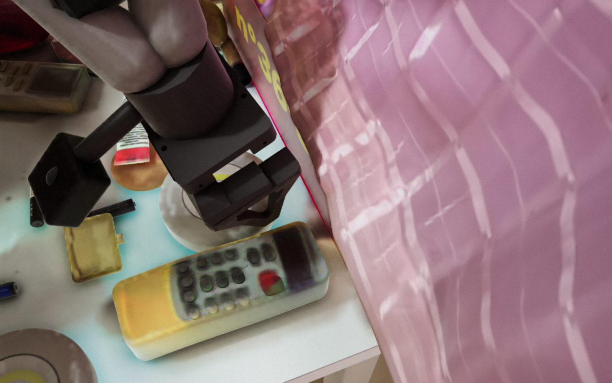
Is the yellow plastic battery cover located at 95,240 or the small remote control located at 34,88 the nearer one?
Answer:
Of the two, the yellow plastic battery cover located at 95,240 and the small remote control located at 34,88, the one nearest the camera is the yellow plastic battery cover.
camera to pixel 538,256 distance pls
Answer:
The picture puts pixel 538,256 at a depth of 0.180 m.
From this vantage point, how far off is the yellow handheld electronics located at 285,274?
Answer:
Along the camera's viewing axis, the yellow handheld electronics located at 285,274 are 0.378 m out.
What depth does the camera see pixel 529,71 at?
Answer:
In this image, the depth of pixel 529,71 is roughly 0.201 m.
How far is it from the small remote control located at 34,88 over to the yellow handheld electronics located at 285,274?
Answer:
Straight-line distance, the small remote control located at 34,88 to the yellow handheld electronics located at 285,274: 0.292 m.
